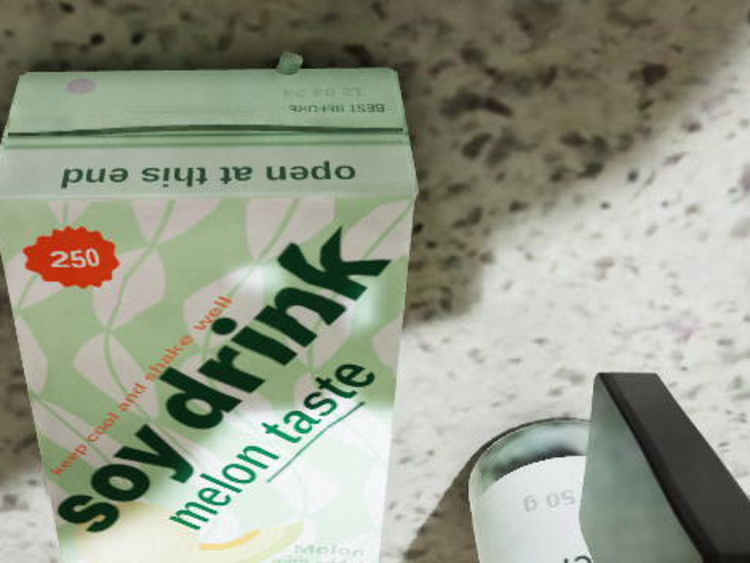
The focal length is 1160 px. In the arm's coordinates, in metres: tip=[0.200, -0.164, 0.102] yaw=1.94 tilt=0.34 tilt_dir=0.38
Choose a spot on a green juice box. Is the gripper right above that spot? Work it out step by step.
Green juice box: at (155, 315)
Where the gripper would land: (228, 199)
Error right in the image ~ -0.013 m
Error up in the image ~ -0.024 m
Image right, in the arm's axes = (cos(yaw), sin(yaw)) = (cos(1.94), sin(1.94)) = (-0.361, 0.933)
Image up, in the arm's axes = (-sin(yaw), cos(yaw)) = (-0.933, -0.361)
Move = error right * image right + error up * image up = -0.013 * (-0.361, 0.933) + (-0.024) * (-0.933, -0.361) = (0.027, -0.003) m
Goal = tip + move = (0.200, -0.164) + (0.027, -0.003) = (0.227, -0.167) m
Distance to move = sqrt(0.027**2 + (-0.003)**2) = 0.027 m
Lined up (within 0.02 m)? 0.027 >= 0.02, so no
